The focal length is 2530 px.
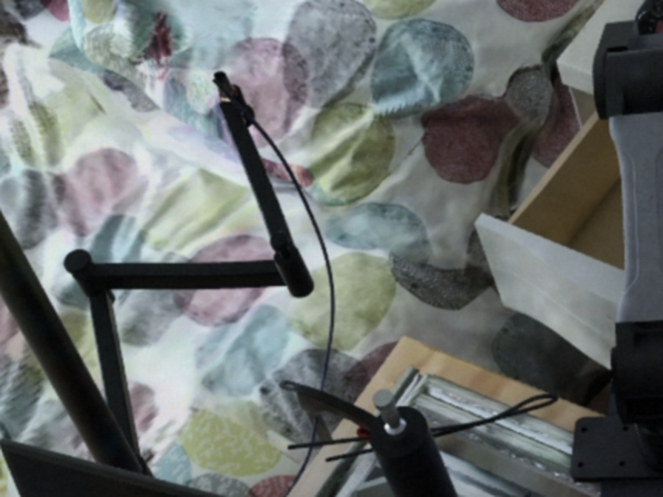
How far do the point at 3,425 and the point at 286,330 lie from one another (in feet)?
1.180

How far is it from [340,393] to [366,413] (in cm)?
50.5

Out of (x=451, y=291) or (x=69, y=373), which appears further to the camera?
(x=451, y=291)

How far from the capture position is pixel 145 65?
326.2cm

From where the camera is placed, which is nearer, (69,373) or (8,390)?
(69,373)

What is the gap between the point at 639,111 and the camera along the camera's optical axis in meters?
2.364

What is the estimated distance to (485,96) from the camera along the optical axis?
301.0 centimetres

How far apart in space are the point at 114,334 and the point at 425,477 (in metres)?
0.994

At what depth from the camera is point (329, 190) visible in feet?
10.071

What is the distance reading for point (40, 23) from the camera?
11.329 feet

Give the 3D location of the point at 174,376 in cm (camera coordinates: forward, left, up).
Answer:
(304.7, 18.9, -15.4)

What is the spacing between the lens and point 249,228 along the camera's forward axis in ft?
10.391

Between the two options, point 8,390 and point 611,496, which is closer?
point 611,496

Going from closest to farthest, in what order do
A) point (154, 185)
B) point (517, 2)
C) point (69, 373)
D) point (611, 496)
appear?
point (69, 373)
point (611, 496)
point (517, 2)
point (154, 185)

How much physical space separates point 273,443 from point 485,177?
0.415m

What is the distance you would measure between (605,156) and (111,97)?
2.435 ft

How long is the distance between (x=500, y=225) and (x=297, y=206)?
40.4cm

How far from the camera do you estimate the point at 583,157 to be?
2881 millimetres

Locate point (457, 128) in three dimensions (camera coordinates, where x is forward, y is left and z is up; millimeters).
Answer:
(3042, -151, 144)

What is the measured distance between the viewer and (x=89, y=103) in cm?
334.3

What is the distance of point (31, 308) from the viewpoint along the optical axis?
6.823 ft

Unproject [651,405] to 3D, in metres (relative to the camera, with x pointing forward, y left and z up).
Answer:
(2.349, -0.296, -0.145)

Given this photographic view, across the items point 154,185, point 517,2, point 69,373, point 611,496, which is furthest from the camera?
point 154,185
